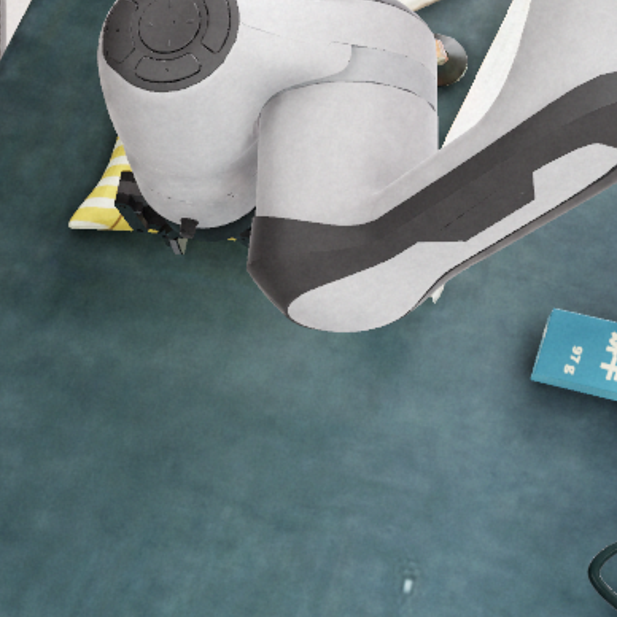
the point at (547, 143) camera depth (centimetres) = 50.1
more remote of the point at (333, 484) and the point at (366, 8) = point at (333, 484)
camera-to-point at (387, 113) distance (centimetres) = 61.7
